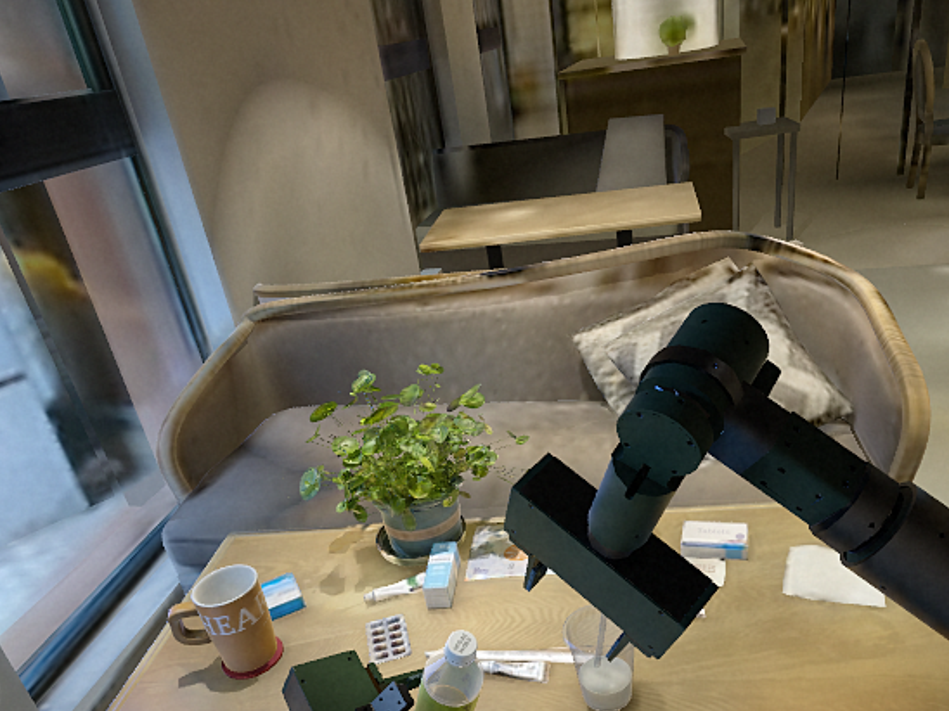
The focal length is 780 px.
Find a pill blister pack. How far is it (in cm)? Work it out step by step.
Pixel: (385, 649)
Endpoints: (367, 643), (408, 635)
Span in pixels = sqrt((408 - 367)**2 + (643 - 635)**2) = 42 px
True span ~ 5.9 cm
Distance = focal length * true span / span in pixels = 780 * 5.9 / 42 = 109.6 cm
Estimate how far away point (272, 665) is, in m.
1.096
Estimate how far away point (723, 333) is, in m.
0.438
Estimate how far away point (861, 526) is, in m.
0.416
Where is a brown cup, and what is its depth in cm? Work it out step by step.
Pixel: (251, 635)
Endpoints: (206, 576), (236, 670)
Span in pixels = sqrt((236 - 206)**2 + (670 - 576)**2) = 99 px
True span ~ 13.9 cm
Distance = focal length * true span / span in pixels = 780 * 13.9 / 99 = 109.5 cm
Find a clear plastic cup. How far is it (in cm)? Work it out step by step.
Pixel: (605, 680)
Endpoints: (578, 683), (631, 680)
Span in pixels = sqrt((631 - 578)**2 + (683 - 680)**2) = 53 px
True span ~ 6.3 cm
Distance = focal length * true span / span in pixels = 780 * 6.3 / 53 = 92.7 cm
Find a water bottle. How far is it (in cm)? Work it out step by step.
Pixel: (447, 689)
Endpoints: (419, 692), (476, 706)
Span in pixels = sqrt((476 - 419)**2 + (706 - 692)**2) = 59 px
True span ~ 5.9 cm
Distance = focal length * true span / span in pixels = 780 * 5.9 / 59 = 78.0 cm
